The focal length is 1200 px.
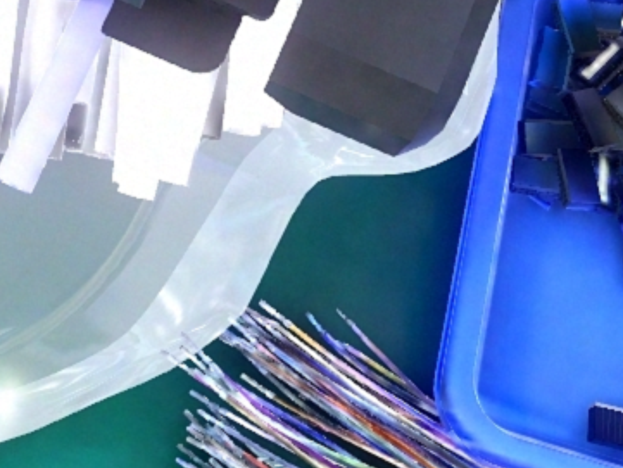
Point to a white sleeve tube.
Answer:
(71, 57)

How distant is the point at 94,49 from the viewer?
1.096ft

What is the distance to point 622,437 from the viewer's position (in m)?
0.387

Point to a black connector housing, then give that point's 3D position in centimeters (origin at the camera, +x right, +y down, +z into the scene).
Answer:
(606, 118), at (10.1, -4.0, 42.0)

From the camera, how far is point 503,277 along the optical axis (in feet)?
1.329

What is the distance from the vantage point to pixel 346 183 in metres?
0.408

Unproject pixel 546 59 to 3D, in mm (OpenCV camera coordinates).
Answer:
(81, -60, 417)

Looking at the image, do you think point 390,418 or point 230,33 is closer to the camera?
point 230,33

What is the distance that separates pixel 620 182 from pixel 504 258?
4.8 centimetres

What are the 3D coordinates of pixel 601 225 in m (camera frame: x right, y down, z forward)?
(0.100, -0.003, 0.422)

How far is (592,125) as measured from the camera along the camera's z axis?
16.38 inches

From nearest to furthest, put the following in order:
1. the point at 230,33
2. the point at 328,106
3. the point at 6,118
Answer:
the point at 328,106 → the point at 230,33 → the point at 6,118

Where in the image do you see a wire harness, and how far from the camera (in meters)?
(233, 389), 0.322 meters

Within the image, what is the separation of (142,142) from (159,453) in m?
0.092

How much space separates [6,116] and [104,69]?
37mm

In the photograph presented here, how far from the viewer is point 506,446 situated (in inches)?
14.08

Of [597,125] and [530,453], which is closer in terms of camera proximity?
[530,453]

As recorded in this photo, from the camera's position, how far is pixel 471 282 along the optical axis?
14.77 inches

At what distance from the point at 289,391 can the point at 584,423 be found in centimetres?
9.6

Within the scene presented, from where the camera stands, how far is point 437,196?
414mm
